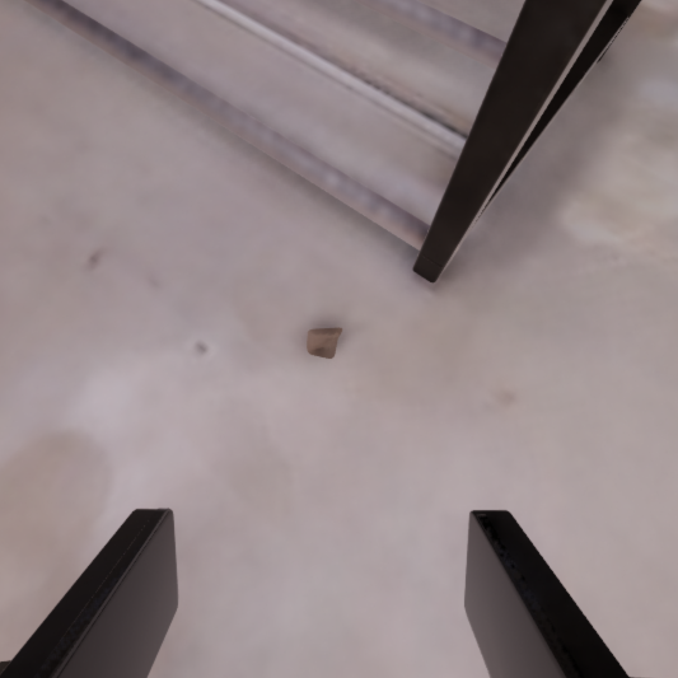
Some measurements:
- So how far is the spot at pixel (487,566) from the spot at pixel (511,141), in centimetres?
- about 9.5 cm
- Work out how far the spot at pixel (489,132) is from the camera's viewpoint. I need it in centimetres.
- about 9.9 cm
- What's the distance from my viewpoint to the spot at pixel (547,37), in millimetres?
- about 73 mm
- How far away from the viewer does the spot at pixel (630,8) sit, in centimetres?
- about 19.2 cm
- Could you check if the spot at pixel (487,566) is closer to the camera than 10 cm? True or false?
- true
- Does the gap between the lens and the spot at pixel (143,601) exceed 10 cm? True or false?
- false
